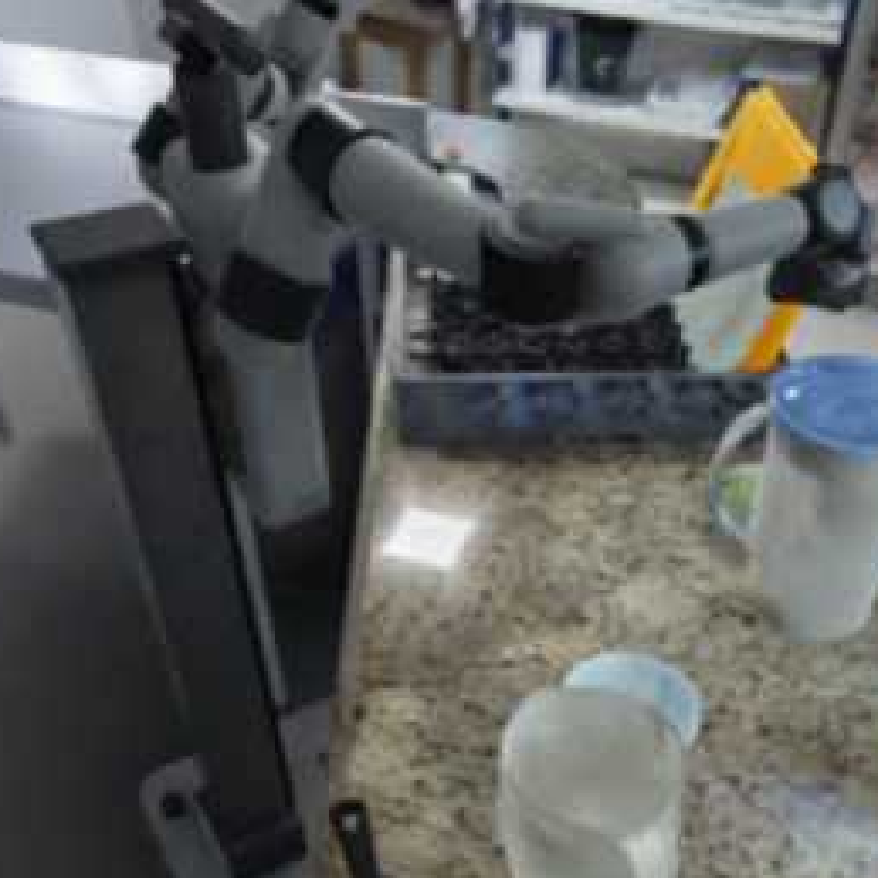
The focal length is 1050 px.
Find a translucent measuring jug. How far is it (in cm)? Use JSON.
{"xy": [622, 822], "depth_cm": 85.6}
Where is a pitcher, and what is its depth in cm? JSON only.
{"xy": [794, 554], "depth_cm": 100.9}
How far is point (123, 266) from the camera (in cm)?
101.0
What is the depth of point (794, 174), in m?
1.271
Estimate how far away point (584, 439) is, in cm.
132.4
